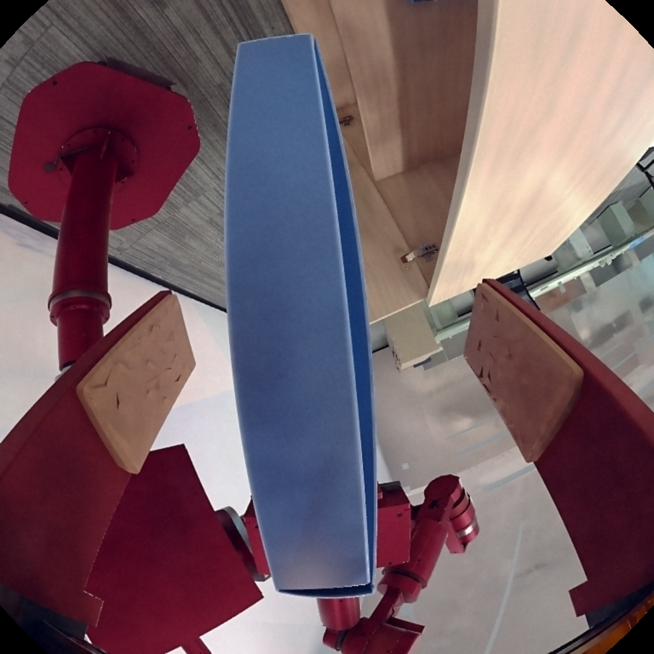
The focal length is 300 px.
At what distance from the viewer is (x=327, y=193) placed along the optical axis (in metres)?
0.085

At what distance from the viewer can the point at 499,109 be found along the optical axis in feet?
0.492

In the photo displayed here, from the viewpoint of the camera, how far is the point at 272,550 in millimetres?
81

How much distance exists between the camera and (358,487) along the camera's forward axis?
82mm

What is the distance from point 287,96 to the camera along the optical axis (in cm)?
8.7

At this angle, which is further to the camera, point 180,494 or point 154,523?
point 180,494

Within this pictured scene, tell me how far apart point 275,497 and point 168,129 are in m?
0.885

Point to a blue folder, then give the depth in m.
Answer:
(296, 300), 0.084 m

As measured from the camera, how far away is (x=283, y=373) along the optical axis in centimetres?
8.3

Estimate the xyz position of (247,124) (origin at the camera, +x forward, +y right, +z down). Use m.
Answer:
(0.086, -0.028, -0.072)

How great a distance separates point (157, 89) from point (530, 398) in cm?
85.6

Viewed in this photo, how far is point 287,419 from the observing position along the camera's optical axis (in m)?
0.083

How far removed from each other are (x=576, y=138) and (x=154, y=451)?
0.701 m

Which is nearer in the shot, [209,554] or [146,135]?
[209,554]

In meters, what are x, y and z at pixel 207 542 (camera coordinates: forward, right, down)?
(0.346, -0.185, 0.332)

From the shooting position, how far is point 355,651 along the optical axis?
17.7 cm

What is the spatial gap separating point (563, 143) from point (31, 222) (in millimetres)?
1629

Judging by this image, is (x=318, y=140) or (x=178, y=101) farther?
(x=178, y=101)
